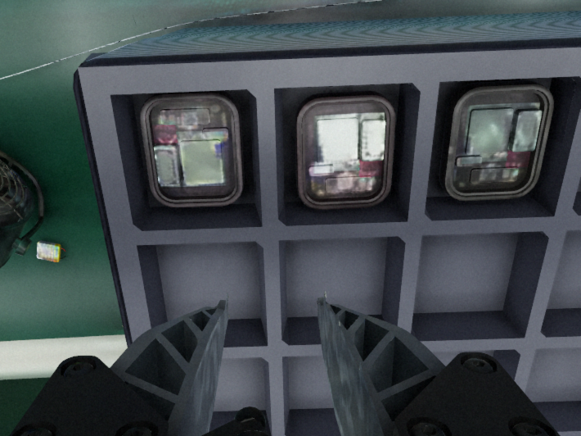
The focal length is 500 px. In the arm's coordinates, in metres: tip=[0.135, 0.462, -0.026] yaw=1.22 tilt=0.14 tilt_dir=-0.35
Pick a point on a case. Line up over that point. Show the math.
Case: pixel (176, 129)
Spot straight below the gripper: (271, 226)
Offset right in the image ≈ -0.034 m
Offset up in the image ≈ 0.034 m
Image right, in the arm's axes = (cos(yaw), sin(yaw)) = (cos(1.22), sin(1.22)) = (0.344, 0.939)
Image up, in the arm's axes = (-sin(yaw), cos(yaw)) = (-0.939, 0.344)
Move = offset right × image right + offset up × image up = -0.034 × (0.344, 0.939) + 0.034 × (-0.939, 0.344) = (-0.044, -0.020) m
Target = tip + move = (0.135, 0.462) + (-0.044, -0.020) = (0.091, 0.442) m
Length of the move = √((-0.044)² + (-0.020)²) = 0.048 m
Lined up before the move (within 0.02 m)? 0.048 ≥ 0.02, so no
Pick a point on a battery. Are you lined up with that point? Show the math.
Battery: pixel (52, 251)
Spot straight below the gripper: (271, 226)
Offset right in the image ≈ -0.180 m
Offset up in the image ≈ -0.115 m
Image right, in the arm's axes = (cos(yaw), sin(yaw)) = (cos(1.22), sin(1.22)) = (0.344, 0.939)
Image up, in the arm's axes = (-sin(yaw), cos(yaw)) = (-0.939, 0.344)
Move = offset right × image right + offset up × image up = -0.180 × (0.344, 0.939) + (-0.115) × (-0.939, 0.344) = (0.046, -0.209) m
Target = tip + move = (0.135, 0.462) + (0.046, -0.209) = (0.181, 0.253) m
Length of the move = √(0.046² + (-0.209)²) = 0.214 m
Lined up (within 0.02 m)? 0.214 ≥ 0.02, so no
